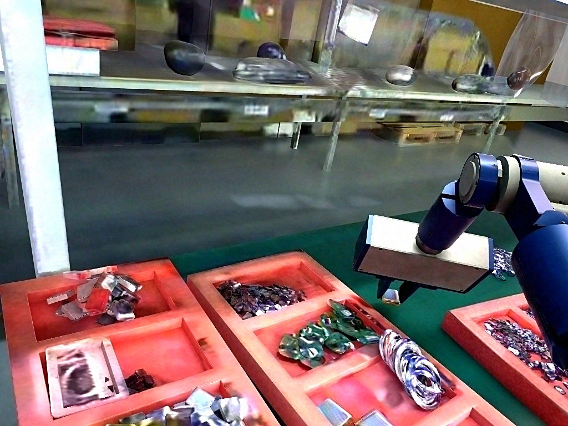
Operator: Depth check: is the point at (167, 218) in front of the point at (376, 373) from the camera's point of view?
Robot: No
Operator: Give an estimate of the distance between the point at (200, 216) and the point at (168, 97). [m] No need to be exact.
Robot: 0.6 m
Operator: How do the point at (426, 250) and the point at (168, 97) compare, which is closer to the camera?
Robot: The point at (426, 250)
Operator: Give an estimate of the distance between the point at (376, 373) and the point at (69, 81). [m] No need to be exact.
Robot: 1.7 m
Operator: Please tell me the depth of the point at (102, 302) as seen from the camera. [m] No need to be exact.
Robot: 0.5 m
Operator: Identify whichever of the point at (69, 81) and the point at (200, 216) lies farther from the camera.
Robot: The point at (200, 216)
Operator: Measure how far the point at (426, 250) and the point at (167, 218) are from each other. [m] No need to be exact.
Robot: 2.0 m
